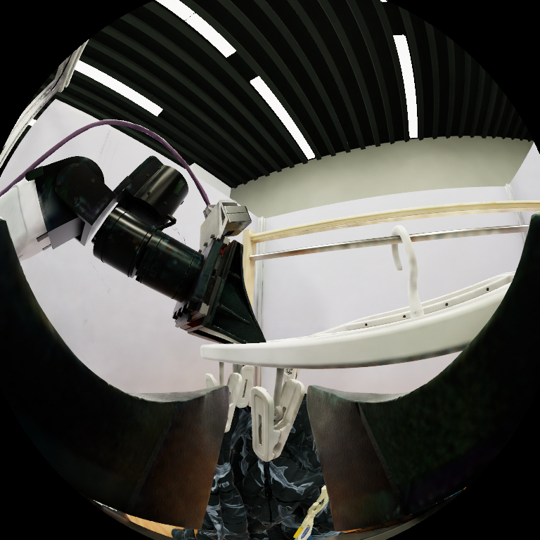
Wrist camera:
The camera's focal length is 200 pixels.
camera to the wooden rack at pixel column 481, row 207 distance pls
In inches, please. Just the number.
5.7
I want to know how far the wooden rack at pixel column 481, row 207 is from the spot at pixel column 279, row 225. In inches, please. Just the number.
32.8
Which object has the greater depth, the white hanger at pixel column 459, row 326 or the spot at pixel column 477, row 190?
spot at pixel column 477, row 190
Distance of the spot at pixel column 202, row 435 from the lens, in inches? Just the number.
2.0
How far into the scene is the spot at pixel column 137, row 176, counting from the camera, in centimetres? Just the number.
16.2
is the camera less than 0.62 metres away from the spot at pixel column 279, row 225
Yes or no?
no
